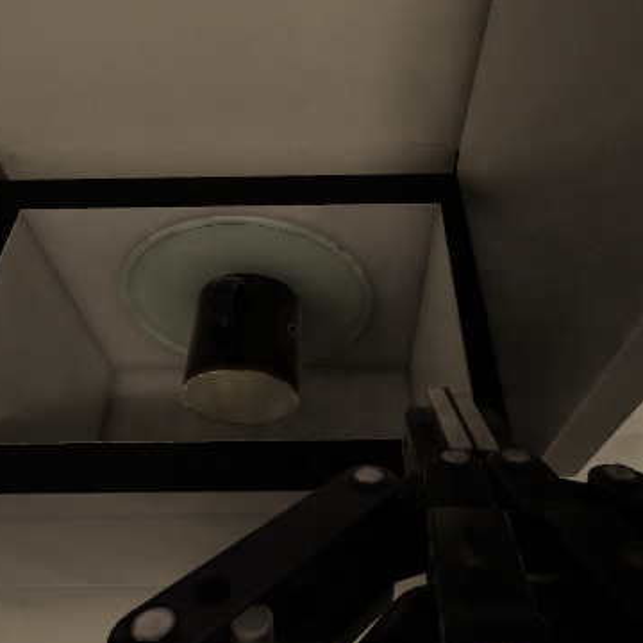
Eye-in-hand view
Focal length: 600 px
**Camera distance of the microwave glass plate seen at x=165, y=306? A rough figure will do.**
That's 0.51 m.

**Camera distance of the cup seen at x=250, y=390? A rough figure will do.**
That's 0.51 m.

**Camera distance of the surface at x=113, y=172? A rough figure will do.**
That's 0.46 m.

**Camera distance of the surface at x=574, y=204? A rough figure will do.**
That's 0.23 m.

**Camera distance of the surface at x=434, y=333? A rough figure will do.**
That's 0.45 m.

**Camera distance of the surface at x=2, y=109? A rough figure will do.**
That's 0.41 m.

